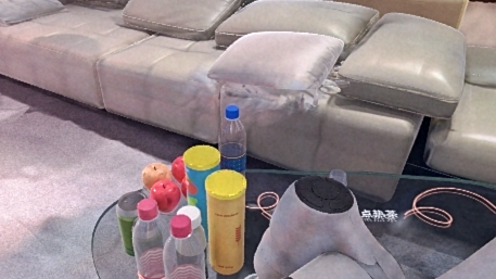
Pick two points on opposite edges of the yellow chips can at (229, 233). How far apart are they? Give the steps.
Physical size ≈ 6.5 cm
Endpoints: (208, 233), (244, 233)
Size in the image = 244 - 208 = 36 px
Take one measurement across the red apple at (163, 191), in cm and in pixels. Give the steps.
Physical size ≈ 7.2 cm
Endpoints: (157, 182), (175, 209)
Size in the image = √((175 - 157)² + (209 - 182)²) = 32 px
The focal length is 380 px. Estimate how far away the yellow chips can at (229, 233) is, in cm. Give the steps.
Distance = focal length × physical size / size in the image = 380 × 6.5 / 36 = 68.6 cm
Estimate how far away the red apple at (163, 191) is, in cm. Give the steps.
Distance = focal length × physical size / size in the image = 380 × 7.2 / 32 = 85.5 cm
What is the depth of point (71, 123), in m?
2.028
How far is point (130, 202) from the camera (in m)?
0.731
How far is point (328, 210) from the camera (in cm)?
42.6
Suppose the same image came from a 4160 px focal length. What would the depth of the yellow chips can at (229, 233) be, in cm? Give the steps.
Distance = focal length × physical size / size in the image = 4160 × 6.5 / 36 = 751.1 cm
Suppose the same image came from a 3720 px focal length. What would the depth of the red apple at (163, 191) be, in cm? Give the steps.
Distance = focal length × physical size / size in the image = 3720 × 7.2 / 32 = 837.0 cm
